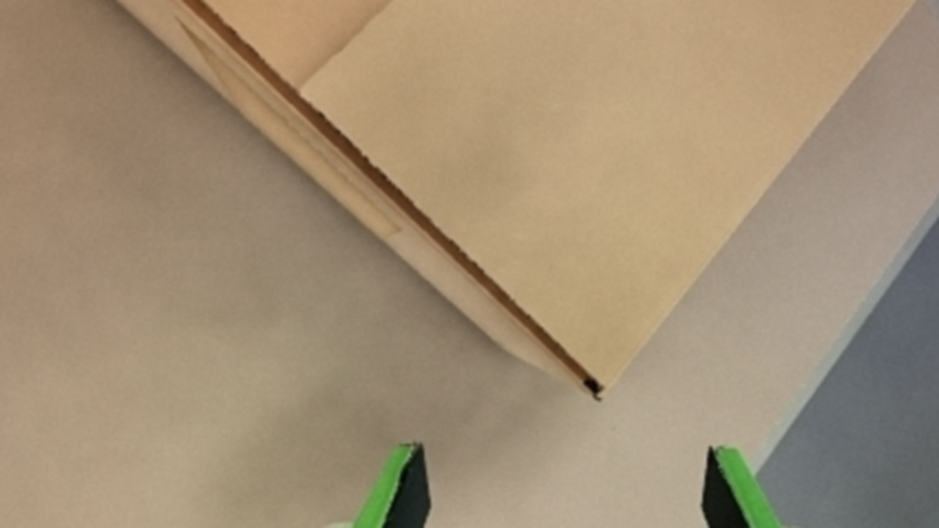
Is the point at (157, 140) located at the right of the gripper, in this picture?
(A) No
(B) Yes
A
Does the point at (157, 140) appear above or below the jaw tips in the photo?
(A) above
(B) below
A
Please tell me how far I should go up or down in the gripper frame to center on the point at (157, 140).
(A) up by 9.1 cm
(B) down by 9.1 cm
A
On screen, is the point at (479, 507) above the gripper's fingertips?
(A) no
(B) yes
A
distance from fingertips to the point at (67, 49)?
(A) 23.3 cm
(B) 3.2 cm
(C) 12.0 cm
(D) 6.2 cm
A
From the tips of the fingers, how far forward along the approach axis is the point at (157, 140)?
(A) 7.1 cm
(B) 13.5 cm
A
